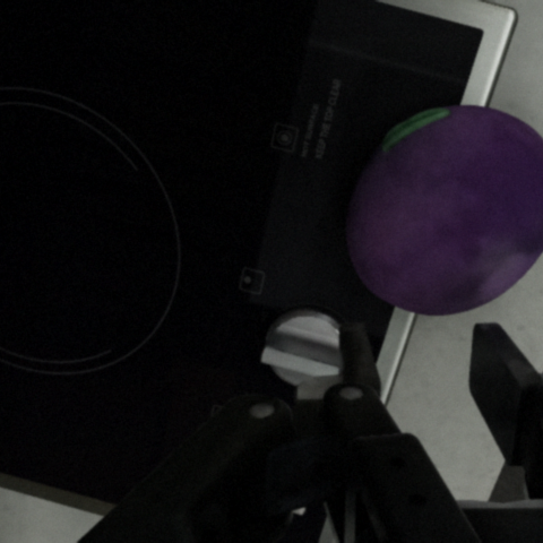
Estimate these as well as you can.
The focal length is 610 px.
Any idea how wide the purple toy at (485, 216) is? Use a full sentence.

The real width of the purple toy at (485, 216) is roughly 7.1 cm.

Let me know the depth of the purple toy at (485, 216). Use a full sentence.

The purple toy at (485, 216) has a depth from the camera of 20.3 cm.

